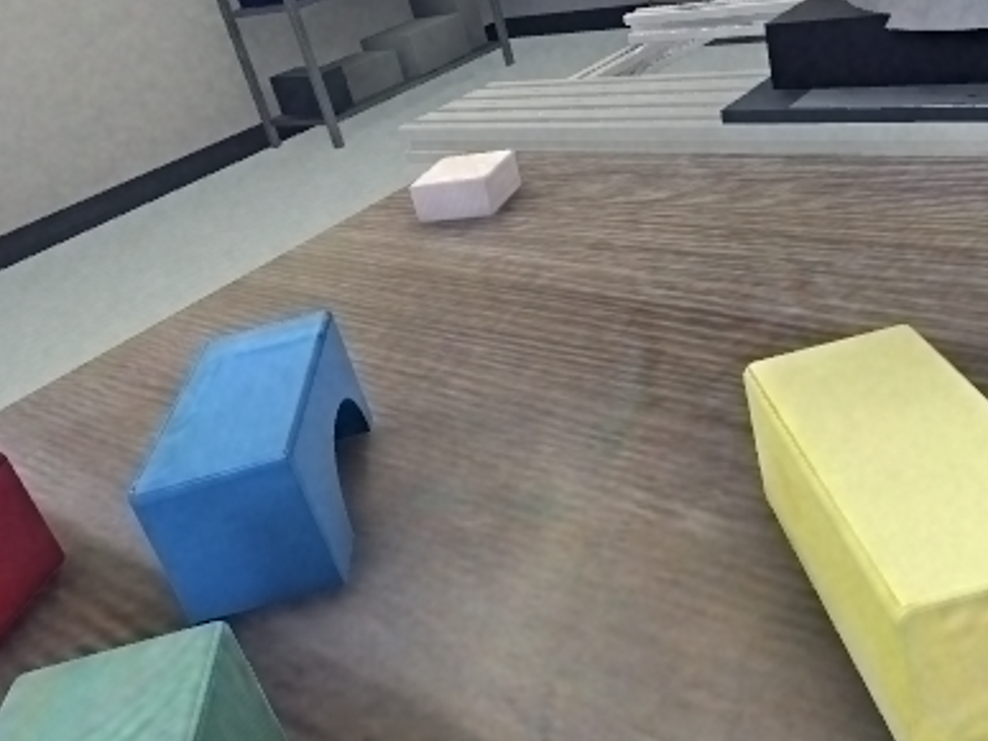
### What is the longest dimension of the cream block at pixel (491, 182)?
Around 41 millimetres, longest side.

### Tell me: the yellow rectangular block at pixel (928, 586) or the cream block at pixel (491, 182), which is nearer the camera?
It's the yellow rectangular block.

